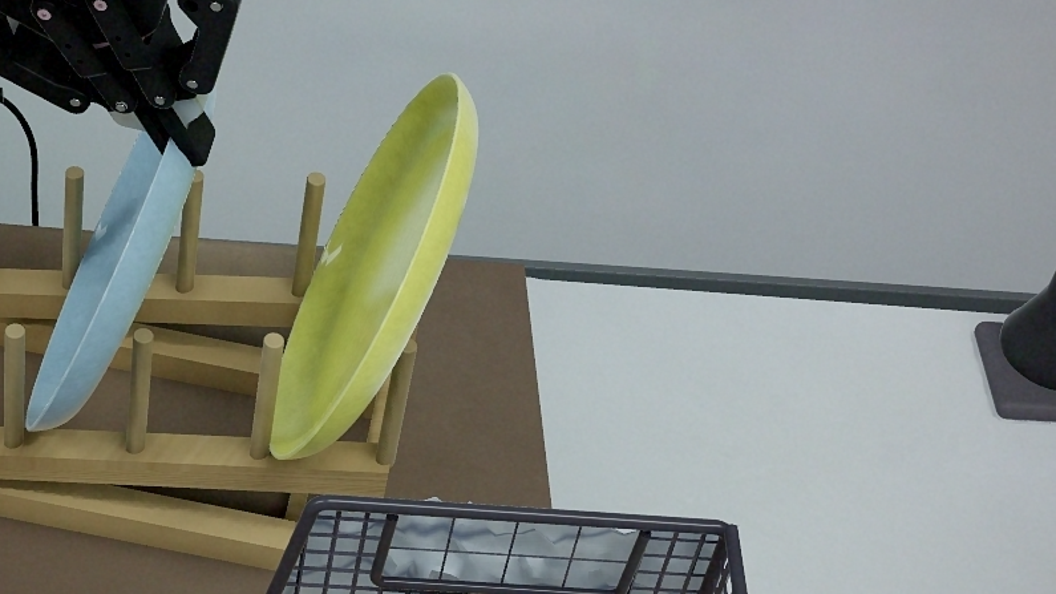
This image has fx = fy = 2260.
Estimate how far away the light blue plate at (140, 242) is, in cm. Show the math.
Physical size ~ 13.9 cm
Edge pixels: (49, 429), (172, 140)
Size in pixels = sqrt((172 - 49)**2 + (429 - 140)**2) = 314 px
Depth = focal length * physical size / size in pixels = 2260 * 13.9 / 314 = 100.0 cm
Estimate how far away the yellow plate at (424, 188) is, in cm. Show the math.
Physical size ~ 17.5 cm
Edge pixels: (290, 459), (464, 85)
Size in pixels = sqrt((464 - 290)**2 + (459 - 85)**2) = 412 px
Depth = focal length * physical size / size in pixels = 2260 * 17.5 / 412 = 96.0 cm
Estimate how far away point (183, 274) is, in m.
1.086
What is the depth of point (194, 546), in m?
1.055
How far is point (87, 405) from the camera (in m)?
1.114
